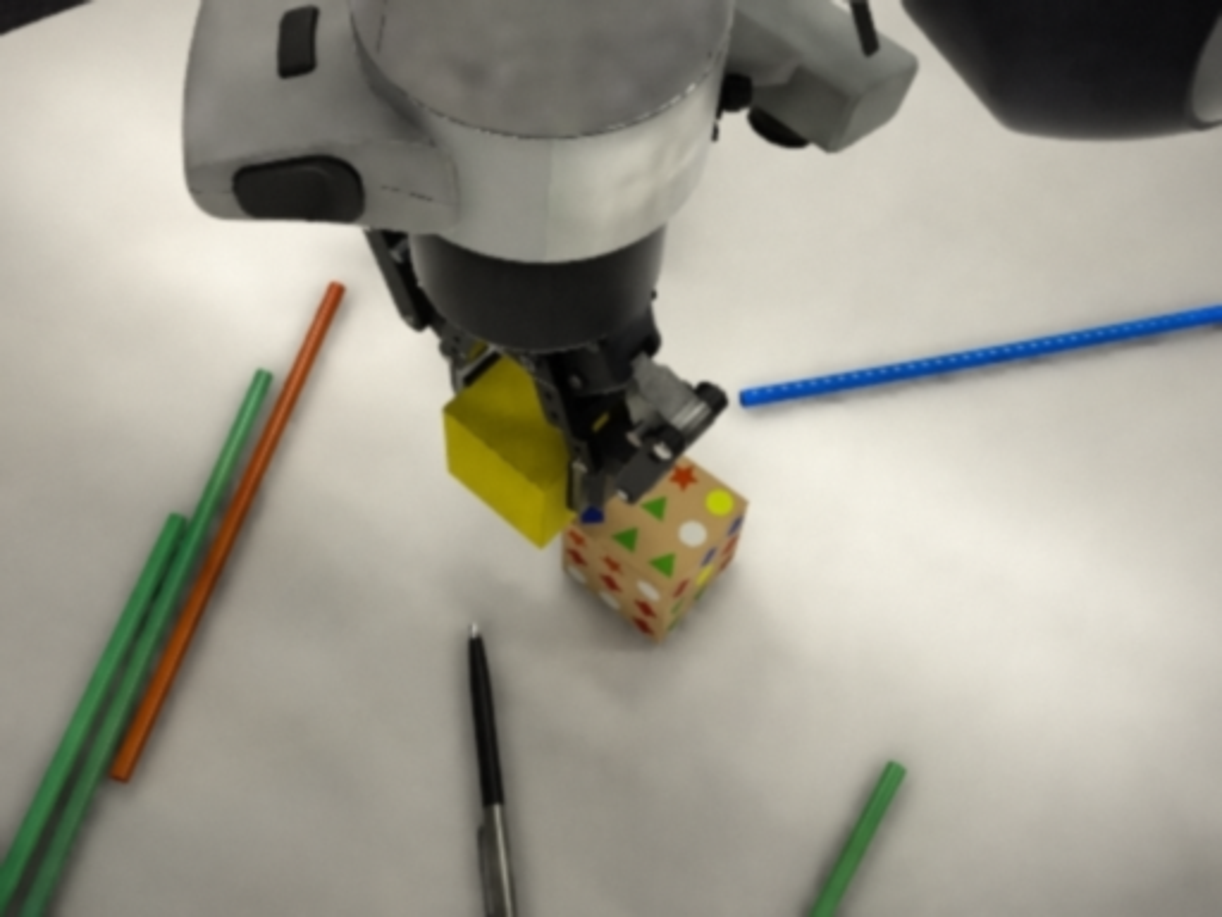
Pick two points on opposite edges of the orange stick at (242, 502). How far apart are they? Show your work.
True size ≈ 24.4 cm
Opposite edges: (118, 780), (340, 284)
Apparent size = sqrt((340 - 118)^2 + (780 - 284)^2) = 543 px
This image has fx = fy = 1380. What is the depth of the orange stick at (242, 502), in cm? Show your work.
Distance = focal length * true size / apparent size = 1380 * 24.4 / 543 = 62.0 cm
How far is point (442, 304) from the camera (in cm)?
38.7
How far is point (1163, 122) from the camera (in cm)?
26.7
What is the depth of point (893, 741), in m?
0.566
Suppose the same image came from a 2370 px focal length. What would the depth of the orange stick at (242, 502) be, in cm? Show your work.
Distance = focal length * true size / apparent size = 2370 * 24.4 / 543 = 106.5 cm
